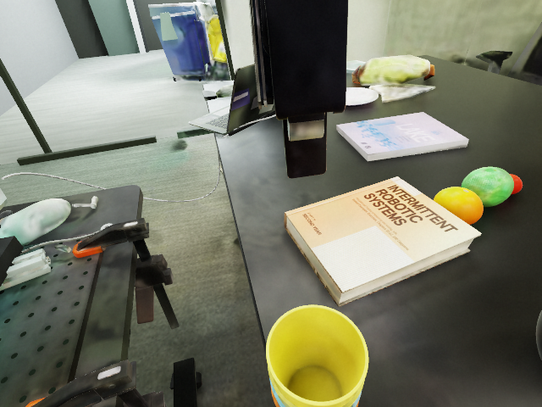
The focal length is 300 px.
How far away does the white blue book located at (395, 141) sit from the point where this was shot (m)? Number only.
Answer:
0.778
So how far away from us is the thick book located at (360, 241) in this picture (m)? Number only.
Answer:
0.463
How far does the white plate located at (354, 93) lie from the point of view of this shot (m)? Number only.
Answer:
1.156
Given 0.6 m, is the yellow cup located at (304, 342) nearer the camera than that? Write 1 for yes and 0 for no.
Answer:
1
When you look at this picture and think about how far things are from the camera, which would you say is nearer, the spot at pixel (202, 355) or the spot at pixel (531, 273)?
Answer:
spot at pixel (531, 273)
Work out how far the white blue book located at (395, 141) is from the thick book located at (360, 241). Answer in m. Number only.
Answer:
0.427
What's the range from the camera to the spot at pixel (310, 327) (m)? Number only.
Answer:
0.276
Pick the nearer of the spot at pixel (241, 334) and the spot at pixel (456, 220).
Answer:
spot at pixel (456, 220)
